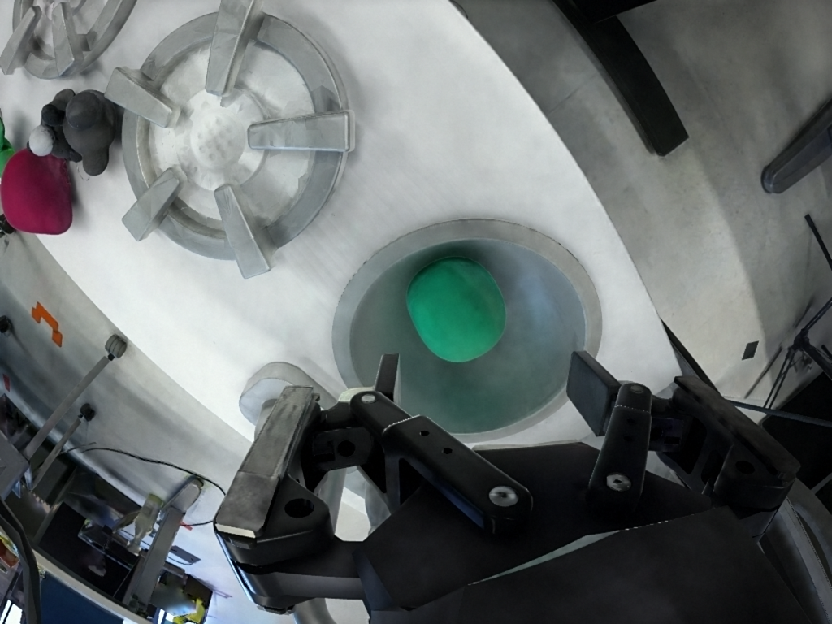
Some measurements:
[request] Report fingertip-to-green plush located at (473,322) range. Use m. Round it.
[reply] about 0.05 m
[request] You're looking through the wrist camera. How would you move to aim straight at the spot at (318,180), in m? Round it.
[reply] 0.08 m to the left, then 0.08 m up
[request] wrist camera: gripper needs up or down to point at the spot at (329,483)?
[reply] down
[request] From the jaws, how far left or right is the spot at (97,79), in m? Round it.
[reply] 0.22 m to the left
[request] I'm aiming for the spot at (329,483): left or right from here?
[reply] left
[request] Determine the vertical component, in the gripper camera image, of the spot at (97,79)'s offset from the gripper's pointing line. Use m. Round it.
[reply] 0.16 m up
